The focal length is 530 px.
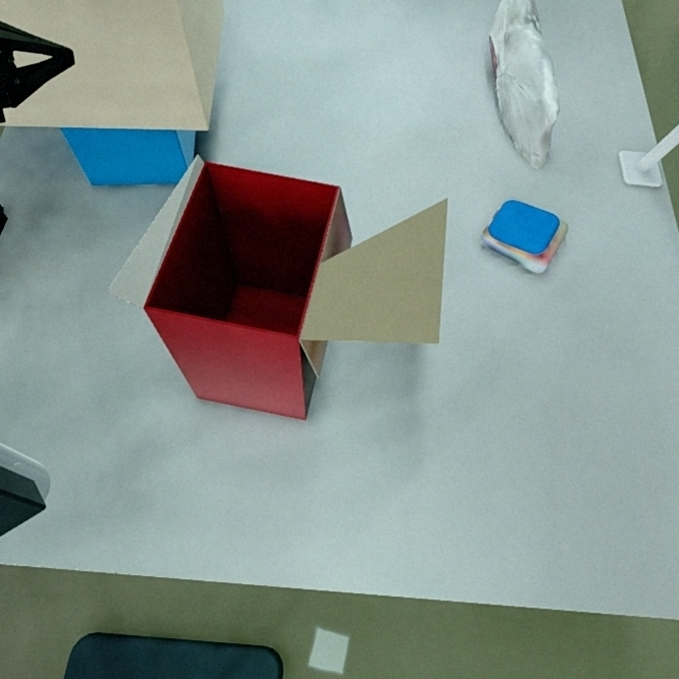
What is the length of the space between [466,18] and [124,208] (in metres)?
0.84

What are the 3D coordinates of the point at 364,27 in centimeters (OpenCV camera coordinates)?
(5.3, -66.7, 114.8)

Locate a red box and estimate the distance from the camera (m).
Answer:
(234, 248), 0.761 m

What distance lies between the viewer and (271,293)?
2.760ft

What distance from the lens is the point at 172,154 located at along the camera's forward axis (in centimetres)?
87.6

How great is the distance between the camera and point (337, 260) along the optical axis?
57.8 centimetres

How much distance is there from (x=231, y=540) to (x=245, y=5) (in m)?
1.10

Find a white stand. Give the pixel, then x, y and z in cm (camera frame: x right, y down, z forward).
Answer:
(637, 166), at (54.6, -31.6, 97.4)

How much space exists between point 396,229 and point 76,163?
0.64 metres

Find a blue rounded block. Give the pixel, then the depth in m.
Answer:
(539, 229), 0.853 m

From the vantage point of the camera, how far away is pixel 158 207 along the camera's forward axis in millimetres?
914

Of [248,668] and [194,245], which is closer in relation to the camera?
[194,245]

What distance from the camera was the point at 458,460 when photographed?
73.4cm

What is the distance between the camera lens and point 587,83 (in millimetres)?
1092

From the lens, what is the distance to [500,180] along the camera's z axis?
0.97 metres

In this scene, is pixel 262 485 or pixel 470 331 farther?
pixel 470 331

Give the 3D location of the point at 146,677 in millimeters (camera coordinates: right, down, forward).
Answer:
(-442, 774, 1215)

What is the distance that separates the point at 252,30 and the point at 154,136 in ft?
1.49

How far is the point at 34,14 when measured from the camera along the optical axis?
25.11 inches

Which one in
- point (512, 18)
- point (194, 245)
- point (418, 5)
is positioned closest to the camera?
point (194, 245)
